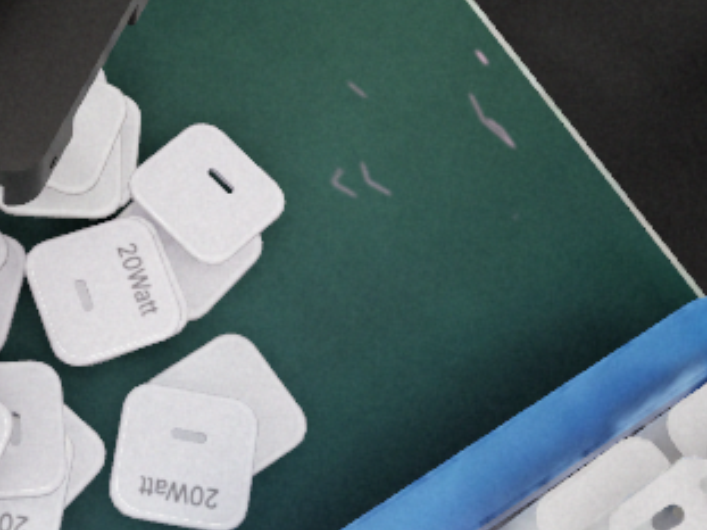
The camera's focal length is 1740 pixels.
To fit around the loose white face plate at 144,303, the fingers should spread 3.1 cm.
